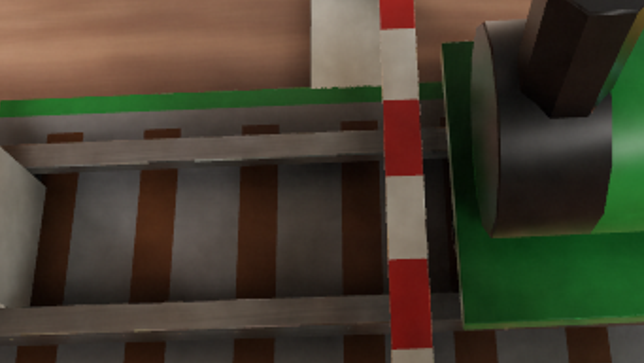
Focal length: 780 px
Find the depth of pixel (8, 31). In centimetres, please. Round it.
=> 22 centimetres
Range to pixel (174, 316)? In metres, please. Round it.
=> 0.16 metres
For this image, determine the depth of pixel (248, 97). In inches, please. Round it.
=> 8 inches
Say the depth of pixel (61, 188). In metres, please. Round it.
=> 0.19 metres
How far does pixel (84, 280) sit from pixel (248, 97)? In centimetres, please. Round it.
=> 6 centimetres
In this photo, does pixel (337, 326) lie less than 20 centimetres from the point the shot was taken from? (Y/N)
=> Y
